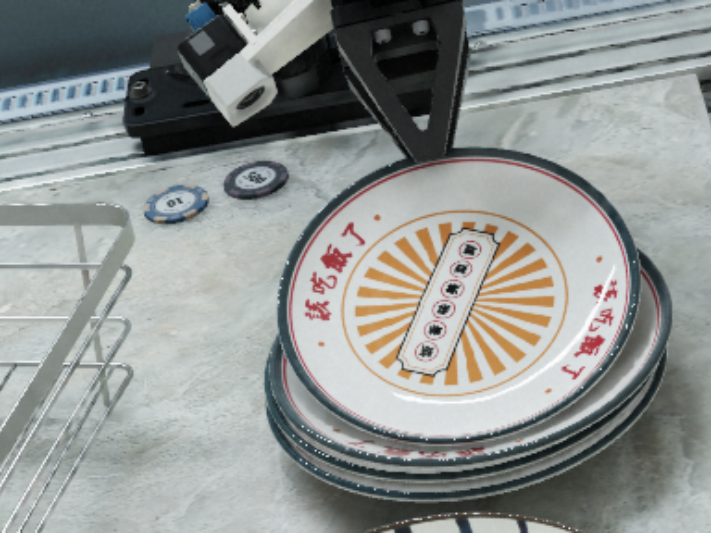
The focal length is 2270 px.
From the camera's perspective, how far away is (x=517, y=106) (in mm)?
1380

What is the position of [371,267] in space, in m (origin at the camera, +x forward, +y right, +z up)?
(1.156, 0.008, 0.000)

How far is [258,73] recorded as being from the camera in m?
1.18

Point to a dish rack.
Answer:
[52,365]

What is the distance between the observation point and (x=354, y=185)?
3.841 ft

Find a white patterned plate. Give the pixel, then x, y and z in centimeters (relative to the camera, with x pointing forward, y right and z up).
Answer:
(523,282), at (113.5, 8.4, -0.8)

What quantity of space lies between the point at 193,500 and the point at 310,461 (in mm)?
70

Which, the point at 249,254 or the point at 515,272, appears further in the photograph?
the point at 249,254

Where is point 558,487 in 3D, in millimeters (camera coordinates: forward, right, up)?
(1070, 95, -104)

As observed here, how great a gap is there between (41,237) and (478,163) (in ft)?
1.03

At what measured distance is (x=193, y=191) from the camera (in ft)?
4.46

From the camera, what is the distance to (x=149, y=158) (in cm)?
140.7

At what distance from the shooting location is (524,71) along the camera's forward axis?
1.41 metres

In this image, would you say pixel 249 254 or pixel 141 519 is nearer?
pixel 141 519

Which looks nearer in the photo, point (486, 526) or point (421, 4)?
point (486, 526)

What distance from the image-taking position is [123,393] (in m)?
1.16

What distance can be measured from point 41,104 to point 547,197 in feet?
1.50

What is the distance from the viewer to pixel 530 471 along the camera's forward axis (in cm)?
106.5

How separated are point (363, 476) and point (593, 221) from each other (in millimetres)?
178
